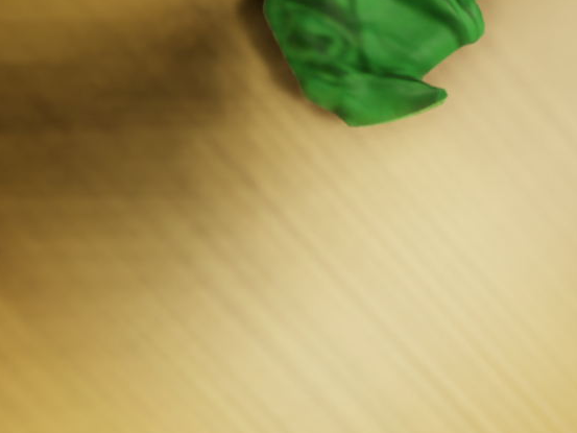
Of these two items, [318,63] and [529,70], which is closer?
[318,63]

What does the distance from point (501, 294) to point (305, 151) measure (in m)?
0.050

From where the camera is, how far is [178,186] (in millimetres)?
181

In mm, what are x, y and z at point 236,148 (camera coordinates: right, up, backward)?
(-10, 13, -180)

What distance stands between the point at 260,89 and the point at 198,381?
0.199ft

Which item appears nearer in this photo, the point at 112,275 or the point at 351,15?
the point at 351,15

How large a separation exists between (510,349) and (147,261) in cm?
7.6

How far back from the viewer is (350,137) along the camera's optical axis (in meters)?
0.181

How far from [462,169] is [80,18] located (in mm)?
79

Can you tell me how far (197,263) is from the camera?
0.184m

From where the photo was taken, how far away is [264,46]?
17.7 cm

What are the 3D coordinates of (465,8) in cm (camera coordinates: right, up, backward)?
(3.0, 3.5, -15.7)

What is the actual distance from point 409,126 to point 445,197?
1.6 cm

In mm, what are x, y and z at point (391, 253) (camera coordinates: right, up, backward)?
(21, -7, -185)

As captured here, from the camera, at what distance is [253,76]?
0.583ft

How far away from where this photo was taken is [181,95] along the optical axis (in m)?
0.178

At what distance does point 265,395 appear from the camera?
0.190 metres

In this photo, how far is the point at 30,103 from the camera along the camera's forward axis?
6.96 inches

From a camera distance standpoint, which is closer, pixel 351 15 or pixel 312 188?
pixel 351 15

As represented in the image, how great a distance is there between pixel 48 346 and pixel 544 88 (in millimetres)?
111

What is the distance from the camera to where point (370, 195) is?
0.183 m
